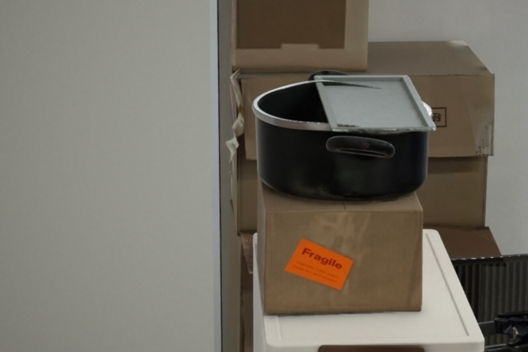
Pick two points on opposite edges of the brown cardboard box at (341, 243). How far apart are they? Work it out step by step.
True size ~ 24.2 cm
Opposite edges: (257, 243), (422, 243)
Size in the image = 422 - 257 = 165 px
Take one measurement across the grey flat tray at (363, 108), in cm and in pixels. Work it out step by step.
True size ~ 14.5 cm
Opposite edges: (321, 103), (422, 103)
Size in the image = 422 - 321 = 101 px
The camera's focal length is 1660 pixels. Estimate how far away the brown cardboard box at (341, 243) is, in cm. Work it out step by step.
Distance = focal length * true size / size in the image = 1660 * 24.2 / 165 = 243.5 cm
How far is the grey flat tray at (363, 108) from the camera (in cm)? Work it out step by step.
Distance = focal length * true size / size in the image = 1660 * 14.5 / 101 = 238.3 cm
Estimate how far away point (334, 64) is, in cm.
337.5
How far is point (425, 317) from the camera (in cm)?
233.5
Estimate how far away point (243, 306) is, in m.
3.472
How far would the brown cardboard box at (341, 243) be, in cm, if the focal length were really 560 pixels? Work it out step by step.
Distance = focal length * true size / size in the image = 560 * 24.2 / 165 = 82.1 cm
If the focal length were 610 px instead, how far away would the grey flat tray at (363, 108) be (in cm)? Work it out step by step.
Distance = focal length * true size / size in the image = 610 * 14.5 / 101 = 87.6 cm
